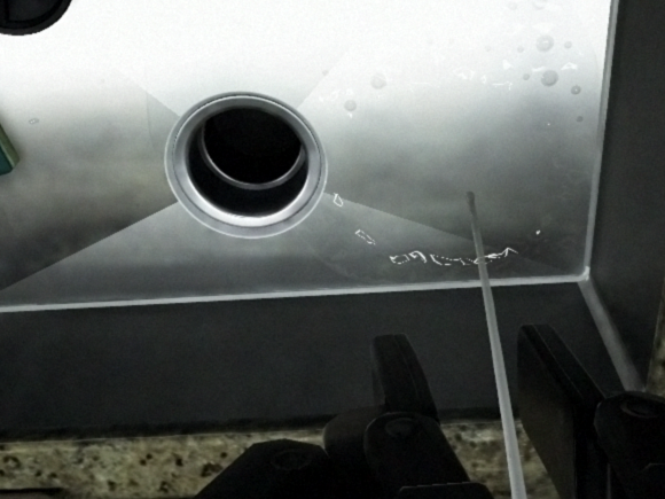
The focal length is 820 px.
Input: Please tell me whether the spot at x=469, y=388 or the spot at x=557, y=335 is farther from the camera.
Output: The spot at x=469, y=388 is deeper.
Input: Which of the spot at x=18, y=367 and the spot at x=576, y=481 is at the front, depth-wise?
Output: Looks like the spot at x=576, y=481.
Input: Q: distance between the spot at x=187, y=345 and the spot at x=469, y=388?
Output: 8.3 inches
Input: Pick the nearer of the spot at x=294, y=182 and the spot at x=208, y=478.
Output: The spot at x=208, y=478 is in front.
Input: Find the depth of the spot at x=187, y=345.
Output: Roughly 24.2 inches.
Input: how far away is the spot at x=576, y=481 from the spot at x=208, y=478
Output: The distance is about 17.9 inches.
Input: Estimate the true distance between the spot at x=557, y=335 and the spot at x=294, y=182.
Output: Straight line: 19.5 inches.
